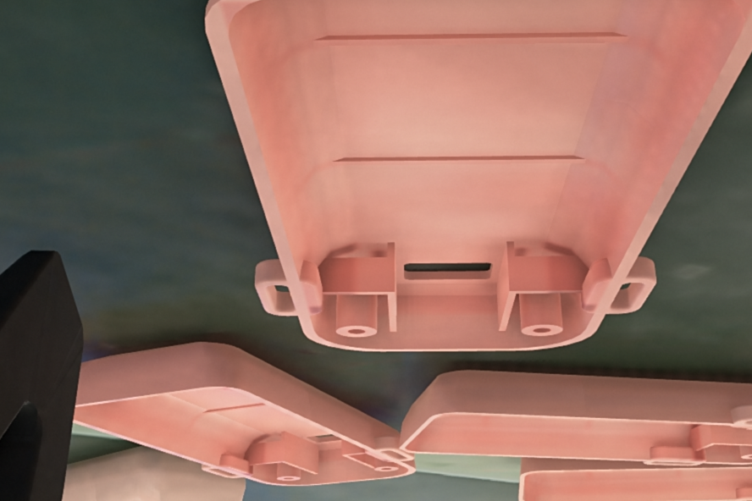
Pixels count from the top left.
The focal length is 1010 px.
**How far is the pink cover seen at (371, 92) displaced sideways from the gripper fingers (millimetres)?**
left: 5 mm

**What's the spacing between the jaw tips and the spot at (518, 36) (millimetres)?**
around 28 mm

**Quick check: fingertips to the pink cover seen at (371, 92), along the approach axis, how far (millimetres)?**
around 11 mm

